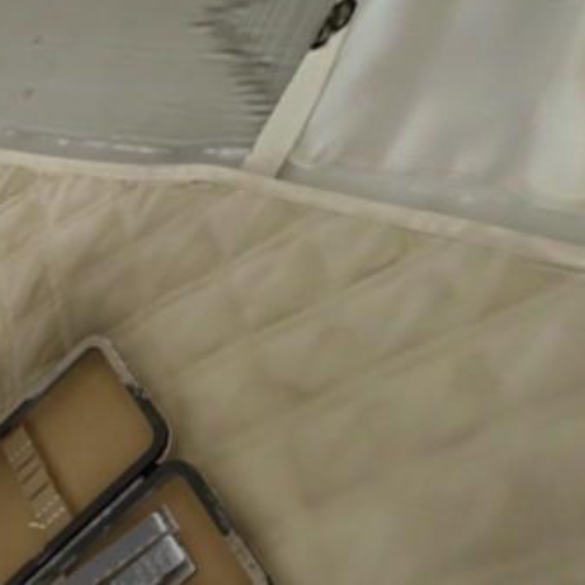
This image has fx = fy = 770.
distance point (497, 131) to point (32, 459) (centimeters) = 19.4
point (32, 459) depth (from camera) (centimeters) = 26.5
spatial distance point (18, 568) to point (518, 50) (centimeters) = 24.1
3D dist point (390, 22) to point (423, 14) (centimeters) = 1.2
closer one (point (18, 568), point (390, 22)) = point (18, 568)
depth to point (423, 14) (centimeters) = 29.6
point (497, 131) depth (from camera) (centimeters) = 26.6
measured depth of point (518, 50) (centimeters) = 27.2
